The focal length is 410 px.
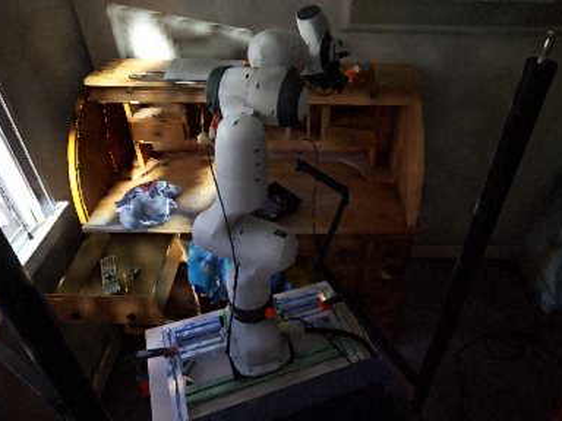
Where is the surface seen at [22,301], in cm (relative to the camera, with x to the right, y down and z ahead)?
(-24.4, 8.7, 41.1)

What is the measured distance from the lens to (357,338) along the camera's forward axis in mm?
1136

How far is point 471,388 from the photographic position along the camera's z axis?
181.3cm

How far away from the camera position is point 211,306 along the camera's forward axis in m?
2.092

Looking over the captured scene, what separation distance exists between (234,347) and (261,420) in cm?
32.4

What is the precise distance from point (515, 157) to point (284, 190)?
3.794 ft

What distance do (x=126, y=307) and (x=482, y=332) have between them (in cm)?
168.1

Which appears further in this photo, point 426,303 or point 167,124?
point 426,303

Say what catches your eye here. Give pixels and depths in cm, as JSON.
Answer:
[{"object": "white cloth", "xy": [139, 211], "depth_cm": 155.9}]

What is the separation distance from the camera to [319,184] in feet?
5.708

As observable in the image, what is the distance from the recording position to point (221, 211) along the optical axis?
0.887m

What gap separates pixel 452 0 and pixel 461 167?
805 mm

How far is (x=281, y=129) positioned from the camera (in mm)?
1789

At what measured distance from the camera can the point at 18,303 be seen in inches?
16.10

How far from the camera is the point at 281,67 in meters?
0.838

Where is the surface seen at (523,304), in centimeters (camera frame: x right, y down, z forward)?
(131.4, 51.2, 214.9)

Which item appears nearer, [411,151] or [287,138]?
[411,151]

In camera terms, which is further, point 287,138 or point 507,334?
point 507,334
